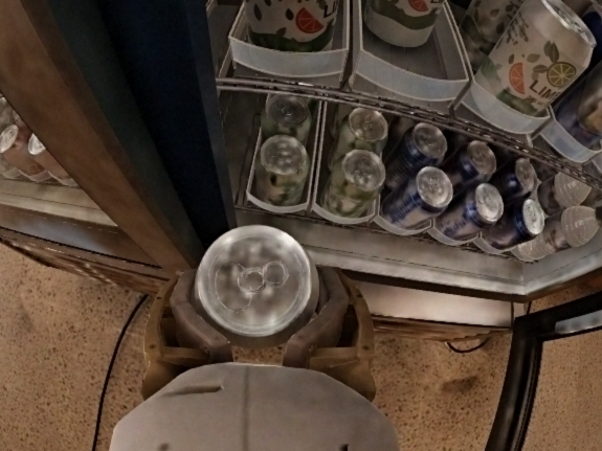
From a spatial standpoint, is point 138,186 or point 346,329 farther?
point 138,186

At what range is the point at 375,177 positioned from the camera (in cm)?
35.1

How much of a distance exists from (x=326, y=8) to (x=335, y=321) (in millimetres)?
182

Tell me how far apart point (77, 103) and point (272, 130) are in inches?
10.42

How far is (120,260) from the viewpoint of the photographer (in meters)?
0.431

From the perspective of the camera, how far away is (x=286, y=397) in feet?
0.240

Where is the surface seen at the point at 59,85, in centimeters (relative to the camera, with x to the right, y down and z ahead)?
(-11.3, -7.0, 10.2)

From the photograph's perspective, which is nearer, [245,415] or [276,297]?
[245,415]

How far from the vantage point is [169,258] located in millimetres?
362

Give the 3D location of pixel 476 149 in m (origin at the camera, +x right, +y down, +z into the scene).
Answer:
(0.258, -0.111, 0.385)

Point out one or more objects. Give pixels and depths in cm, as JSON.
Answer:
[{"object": "tall can", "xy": [580, 120], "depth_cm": 18.1}, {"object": "white can", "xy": [408, 21], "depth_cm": 20.9}]

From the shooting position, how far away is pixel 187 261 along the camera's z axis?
36.5 centimetres

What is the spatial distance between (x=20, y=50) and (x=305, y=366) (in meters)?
0.195

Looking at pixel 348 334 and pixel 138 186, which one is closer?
pixel 348 334

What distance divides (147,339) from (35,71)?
0.138 meters

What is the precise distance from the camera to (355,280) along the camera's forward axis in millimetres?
540

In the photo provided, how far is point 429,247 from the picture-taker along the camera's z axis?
530 mm

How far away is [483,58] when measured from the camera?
22.4 centimetres
